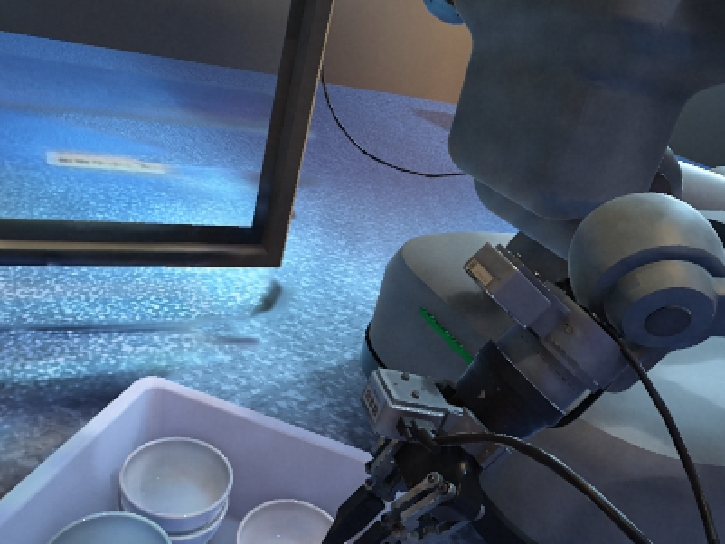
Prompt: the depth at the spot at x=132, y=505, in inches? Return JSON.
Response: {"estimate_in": 24.0}

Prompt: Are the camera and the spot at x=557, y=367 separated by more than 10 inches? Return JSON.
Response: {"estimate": true}

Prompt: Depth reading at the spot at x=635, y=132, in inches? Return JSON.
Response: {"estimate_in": 24.0}

